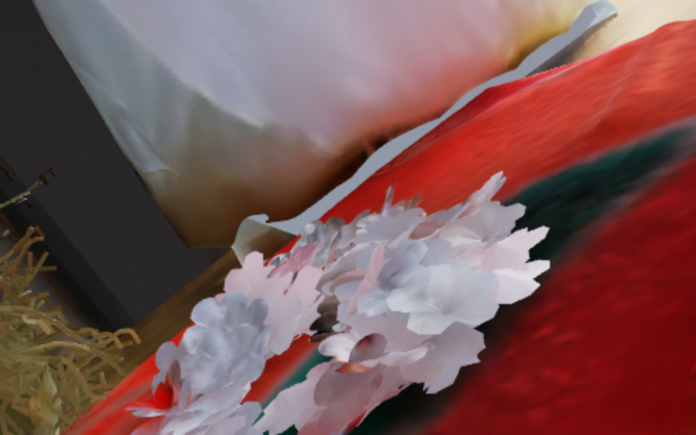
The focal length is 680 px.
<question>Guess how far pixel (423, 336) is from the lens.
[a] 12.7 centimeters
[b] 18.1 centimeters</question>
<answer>a</answer>
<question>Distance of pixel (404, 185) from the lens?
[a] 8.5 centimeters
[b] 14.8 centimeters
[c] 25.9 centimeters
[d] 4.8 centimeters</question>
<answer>c</answer>
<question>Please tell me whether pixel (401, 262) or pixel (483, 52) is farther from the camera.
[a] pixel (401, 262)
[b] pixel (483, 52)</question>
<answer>b</answer>
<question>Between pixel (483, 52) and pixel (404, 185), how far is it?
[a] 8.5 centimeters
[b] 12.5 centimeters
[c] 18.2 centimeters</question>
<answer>a</answer>
